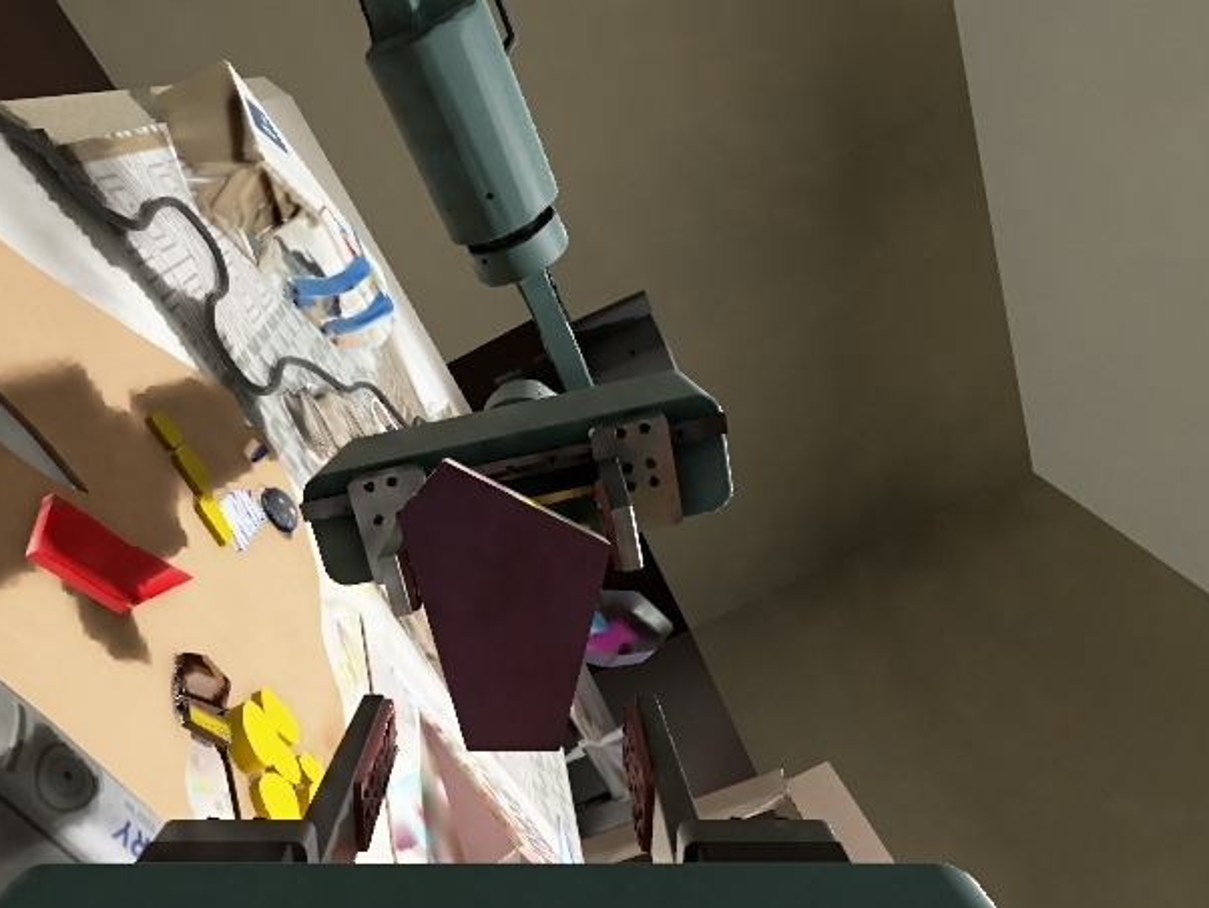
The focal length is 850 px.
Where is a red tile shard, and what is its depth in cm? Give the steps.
Position in the image: (85, 543)
Endpoints: (36, 521), (156, 596)
Size in pixels = √((156 - 36)² + (596 - 521)²) = 142 px
Physical size ≈ 5.3 cm
Depth = focal length × physical size / size in pixels = 850 × 5.3 / 142 = 31.7 cm
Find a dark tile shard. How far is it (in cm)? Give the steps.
Position in the image: (491, 605)
Endpoints: (457, 718), (514, 492)
Size in pixels = √((514 - 457)² + (718 - 492)²) = 233 px
Physical size ≈ 6.7 cm
Depth = focal length × physical size / size in pixels = 850 × 6.7 / 233 = 24.4 cm
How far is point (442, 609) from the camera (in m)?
0.232
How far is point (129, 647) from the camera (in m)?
0.315
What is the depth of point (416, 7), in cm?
35.9
